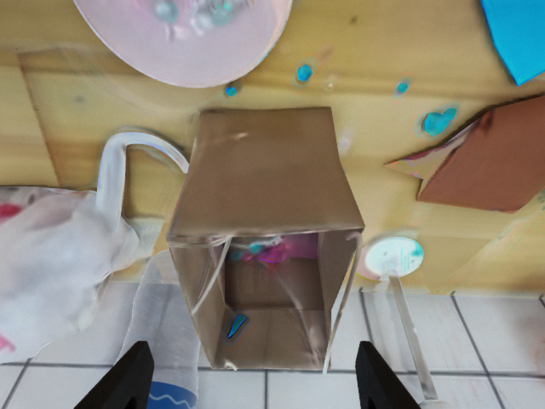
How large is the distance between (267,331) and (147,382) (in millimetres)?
155

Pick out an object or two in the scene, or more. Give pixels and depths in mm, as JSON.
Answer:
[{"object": "white stand", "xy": [385, 266], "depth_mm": 301}, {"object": "brown paper sheet", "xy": [492, 176], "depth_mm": 237}, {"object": "brown paper bag", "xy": [267, 194], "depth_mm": 149}, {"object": "white plastic bag", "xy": [50, 285], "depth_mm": 209}]

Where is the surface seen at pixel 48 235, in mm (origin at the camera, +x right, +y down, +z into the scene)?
(-147, 20, 214)

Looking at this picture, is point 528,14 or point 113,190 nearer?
point 528,14

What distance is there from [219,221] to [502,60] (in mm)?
181

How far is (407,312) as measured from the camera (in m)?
0.265

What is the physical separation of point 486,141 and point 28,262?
11.99 inches

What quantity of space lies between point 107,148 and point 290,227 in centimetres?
15.3

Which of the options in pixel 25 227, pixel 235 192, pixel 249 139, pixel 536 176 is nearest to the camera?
pixel 235 192

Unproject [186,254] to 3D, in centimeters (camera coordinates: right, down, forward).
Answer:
(-4.2, 2.4, 15.8)

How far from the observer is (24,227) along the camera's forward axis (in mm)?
214

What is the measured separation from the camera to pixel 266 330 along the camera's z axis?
0.824ft

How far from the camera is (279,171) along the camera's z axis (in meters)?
0.159

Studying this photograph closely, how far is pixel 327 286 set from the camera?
0.621 feet

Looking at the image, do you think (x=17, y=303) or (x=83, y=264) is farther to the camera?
(x=83, y=264)

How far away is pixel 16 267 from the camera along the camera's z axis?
20.0cm

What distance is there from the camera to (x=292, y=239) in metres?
0.271

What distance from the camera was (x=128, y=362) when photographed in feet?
0.307
